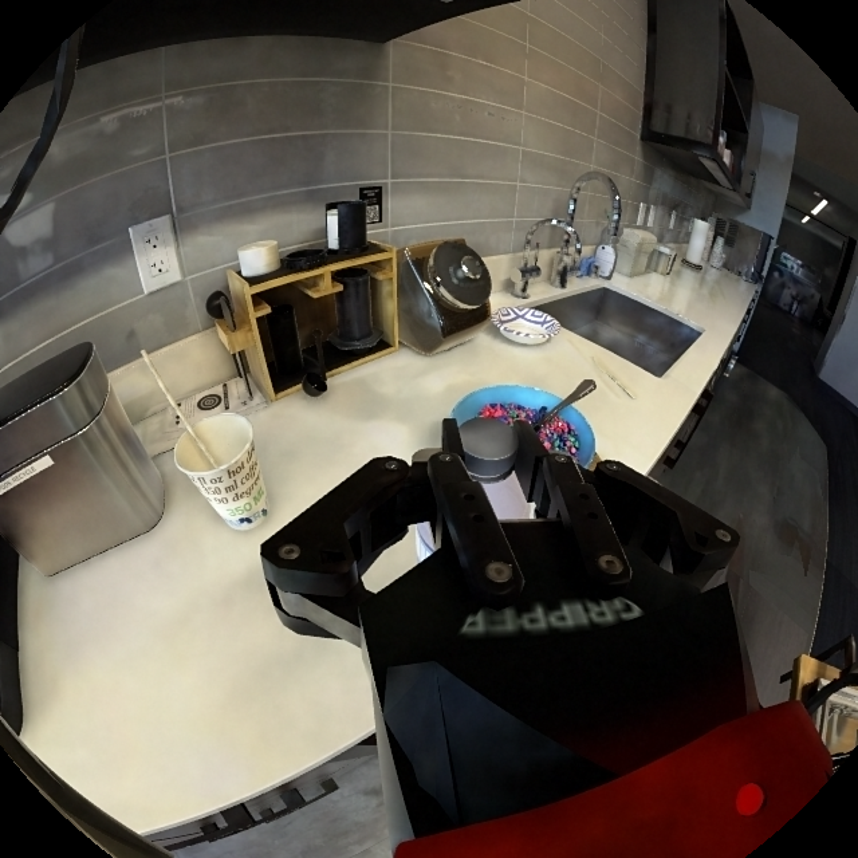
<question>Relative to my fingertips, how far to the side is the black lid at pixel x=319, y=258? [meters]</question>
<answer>0.179m to the left.</answer>
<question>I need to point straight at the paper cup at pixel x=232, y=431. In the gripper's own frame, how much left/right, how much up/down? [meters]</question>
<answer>0.236m to the left, 0.072m down.</answer>
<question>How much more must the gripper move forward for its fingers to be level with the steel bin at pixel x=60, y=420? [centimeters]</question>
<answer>Approx. 5.9cm.</answer>
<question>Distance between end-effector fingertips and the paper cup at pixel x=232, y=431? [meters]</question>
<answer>Approx. 0.305m.</answer>
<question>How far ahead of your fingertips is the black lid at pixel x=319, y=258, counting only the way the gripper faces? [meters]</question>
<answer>Approx. 0.381m.</answer>
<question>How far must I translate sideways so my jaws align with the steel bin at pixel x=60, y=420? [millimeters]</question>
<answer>374mm to the left.</answer>
